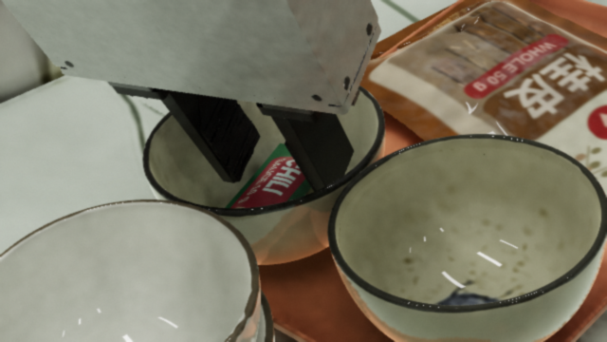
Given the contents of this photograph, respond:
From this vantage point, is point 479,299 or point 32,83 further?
point 32,83

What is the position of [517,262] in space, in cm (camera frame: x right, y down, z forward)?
(9.5, 4.1, 54.3)

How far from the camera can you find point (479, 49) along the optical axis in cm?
66.8

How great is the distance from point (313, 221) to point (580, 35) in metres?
0.238

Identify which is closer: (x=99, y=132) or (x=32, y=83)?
(x=99, y=132)

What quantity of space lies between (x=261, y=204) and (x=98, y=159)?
0.152 metres

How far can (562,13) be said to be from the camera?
727mm

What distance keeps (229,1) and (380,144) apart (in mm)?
137

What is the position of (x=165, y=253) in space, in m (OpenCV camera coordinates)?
(-0.057, 0.034, 0.508)

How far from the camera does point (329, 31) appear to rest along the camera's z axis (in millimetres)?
458

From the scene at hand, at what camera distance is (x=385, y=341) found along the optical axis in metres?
0.531

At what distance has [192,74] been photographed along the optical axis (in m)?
0.500

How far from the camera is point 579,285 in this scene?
0.470 meters

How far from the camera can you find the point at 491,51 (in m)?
0.666

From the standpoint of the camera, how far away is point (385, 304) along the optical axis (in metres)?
0.471

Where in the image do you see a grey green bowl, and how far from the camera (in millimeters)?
[510,204], 549 millimeters

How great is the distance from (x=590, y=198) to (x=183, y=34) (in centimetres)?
18.1

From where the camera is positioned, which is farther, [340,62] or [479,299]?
[479,299]
